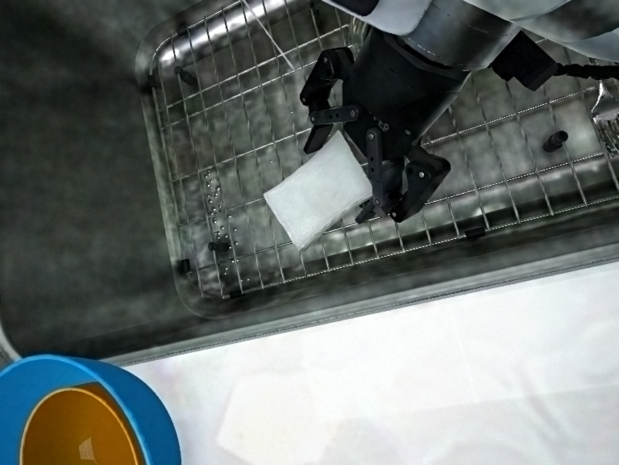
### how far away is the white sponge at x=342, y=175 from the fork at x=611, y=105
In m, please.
0.245 m

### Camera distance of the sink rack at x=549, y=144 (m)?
0.343 m

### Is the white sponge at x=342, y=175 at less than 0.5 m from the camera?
Yes

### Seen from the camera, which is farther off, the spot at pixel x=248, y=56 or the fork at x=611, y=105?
The spot at pixel x=248, y=56

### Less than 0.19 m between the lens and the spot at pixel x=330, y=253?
No

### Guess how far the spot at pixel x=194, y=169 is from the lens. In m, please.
0.489 m

